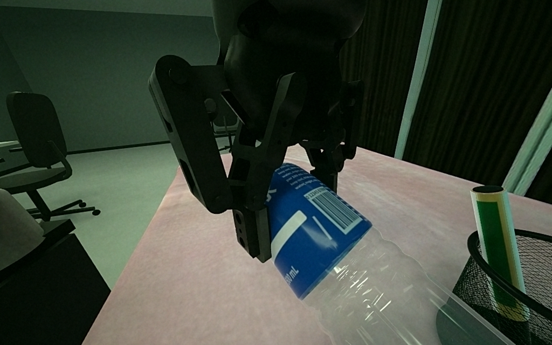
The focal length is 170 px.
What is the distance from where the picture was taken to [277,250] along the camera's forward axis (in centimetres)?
9.8

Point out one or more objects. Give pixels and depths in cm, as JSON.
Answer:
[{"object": "black pen holder", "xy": [523, 298], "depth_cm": 9.4}]

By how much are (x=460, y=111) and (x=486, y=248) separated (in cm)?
83.2

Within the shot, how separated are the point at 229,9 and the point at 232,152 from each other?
63 millimetres

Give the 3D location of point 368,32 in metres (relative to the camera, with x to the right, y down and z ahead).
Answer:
(0.431, -0.652, 0.808)

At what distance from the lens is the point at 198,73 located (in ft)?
0.217

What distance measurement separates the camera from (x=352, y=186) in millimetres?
419

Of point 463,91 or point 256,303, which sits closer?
point 256,303

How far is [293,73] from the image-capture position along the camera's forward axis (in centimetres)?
7.7

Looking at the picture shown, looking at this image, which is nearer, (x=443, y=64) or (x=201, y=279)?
(x=201, y=279)

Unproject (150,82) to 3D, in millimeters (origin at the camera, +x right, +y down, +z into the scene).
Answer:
(-46, -33, 63)

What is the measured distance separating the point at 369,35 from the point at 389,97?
0.310 m

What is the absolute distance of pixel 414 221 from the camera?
294mm

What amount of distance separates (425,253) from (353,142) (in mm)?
215

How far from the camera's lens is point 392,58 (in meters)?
0.845

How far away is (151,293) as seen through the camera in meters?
0.207

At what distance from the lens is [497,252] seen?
12.1cm

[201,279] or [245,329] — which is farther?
[201,279]
